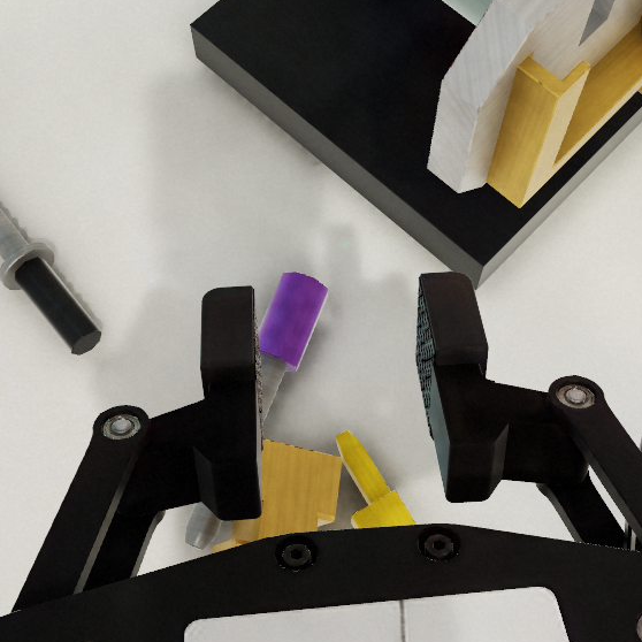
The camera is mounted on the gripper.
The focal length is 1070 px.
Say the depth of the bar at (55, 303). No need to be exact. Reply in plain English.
Maybe 28 centimetres.
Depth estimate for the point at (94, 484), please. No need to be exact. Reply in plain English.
The point at (94, 484) sits about 13 centimetres away.
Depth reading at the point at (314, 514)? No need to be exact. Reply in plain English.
26 centimetres or so.
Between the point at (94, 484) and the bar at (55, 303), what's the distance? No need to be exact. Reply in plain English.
The distance is about 16 centimetres.
